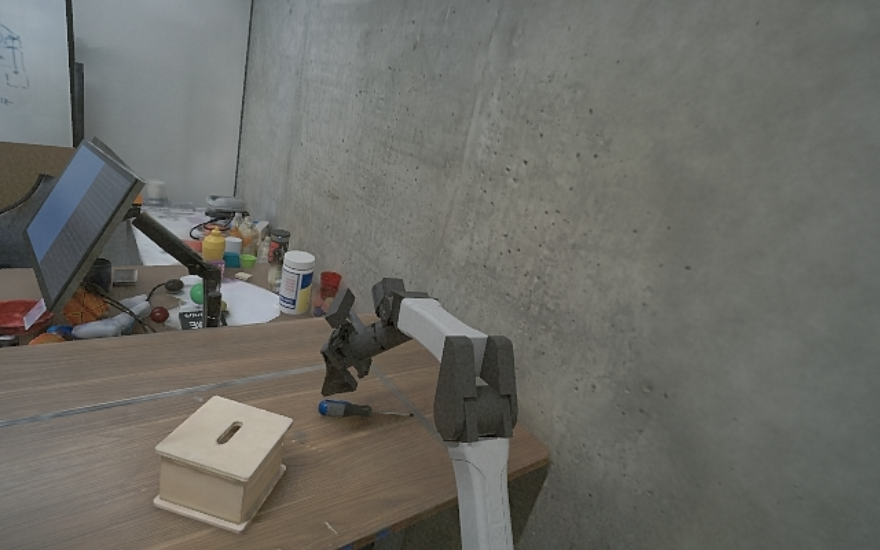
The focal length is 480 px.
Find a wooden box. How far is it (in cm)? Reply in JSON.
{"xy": [209, 447], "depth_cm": 72.3}
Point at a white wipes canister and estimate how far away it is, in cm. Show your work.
Pixel: (301, 275)
Edges: (292, 314), (299, 251)
Apparent size = √((299 − 292)² + (314 − 251)²) = 63 px
Actual size ≈ 22.6 cm
Distance from the camera = focal length × actual size / apparent size = 480 × 22.6 / 63 = 172.2 cm
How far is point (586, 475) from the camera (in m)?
1.03
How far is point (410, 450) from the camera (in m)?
0.98
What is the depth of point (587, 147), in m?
1.00
